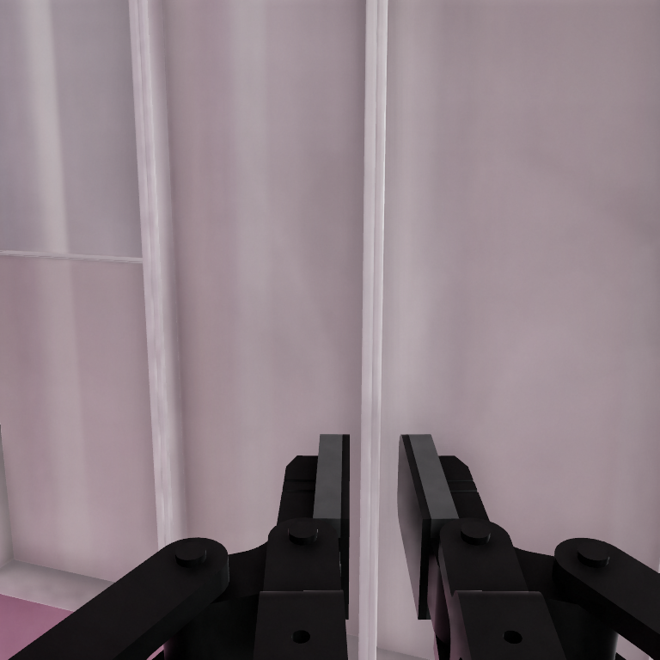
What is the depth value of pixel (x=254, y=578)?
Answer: Approximately 128 millimeters.
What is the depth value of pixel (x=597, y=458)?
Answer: Approximately 172 millimeters.
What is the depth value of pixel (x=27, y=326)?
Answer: Approximately 224 millimeters.
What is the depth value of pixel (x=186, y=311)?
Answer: Approximately 204 millimeters.
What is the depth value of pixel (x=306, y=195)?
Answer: Approximately 185 millimeters.
